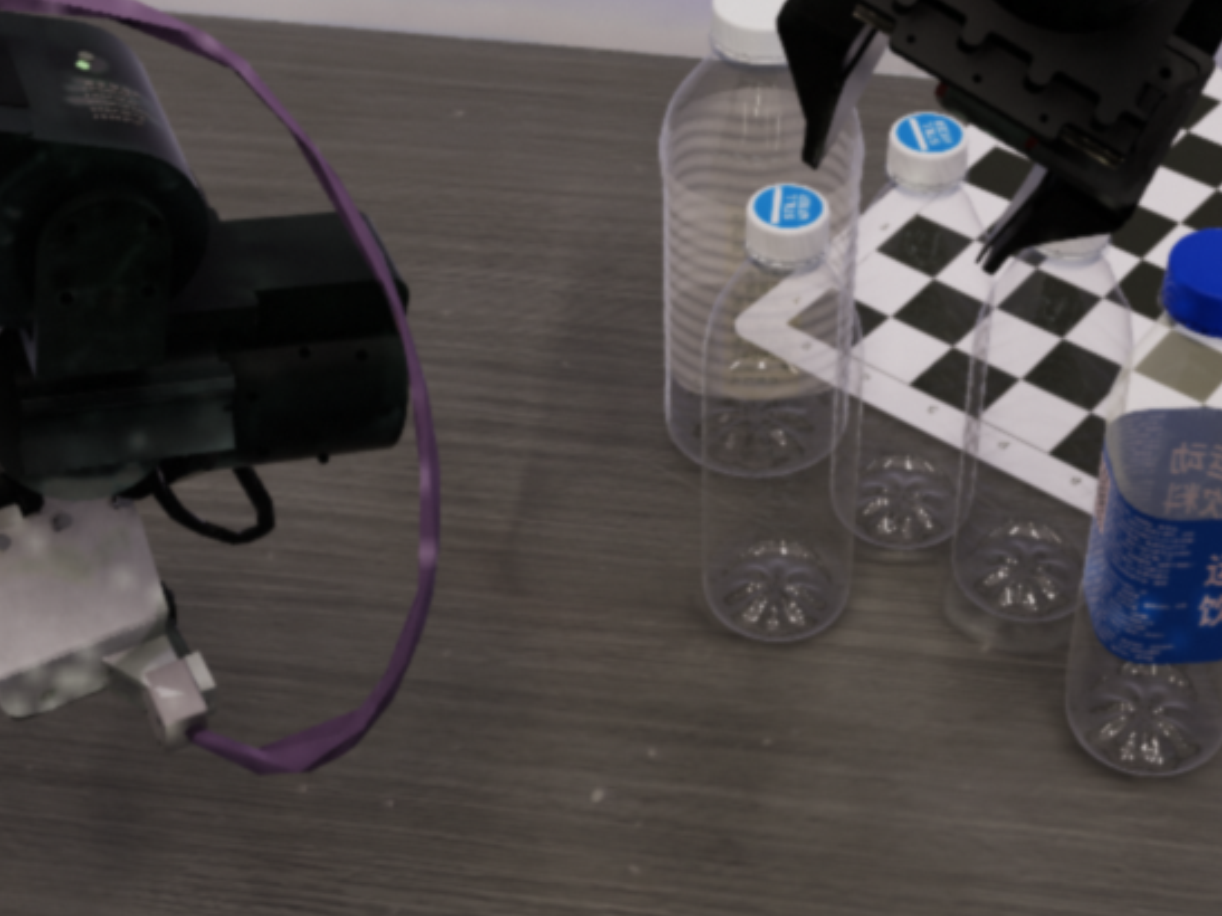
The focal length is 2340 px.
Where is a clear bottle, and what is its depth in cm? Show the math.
Position in the image: (767, 564)
Endpoints: (701, 437), (859, 441)
Size in pixels = √((859 - 701)² + (441 - 437)²) = 158 px
Real size ≈ 6.1 cm
Distance from the camera = focal length · real size / size in pixels = 2340 · 6.1 / 158 = 90.3 cm
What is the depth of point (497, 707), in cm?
93.3
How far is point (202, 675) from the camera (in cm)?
74.9
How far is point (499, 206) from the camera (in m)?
1.187
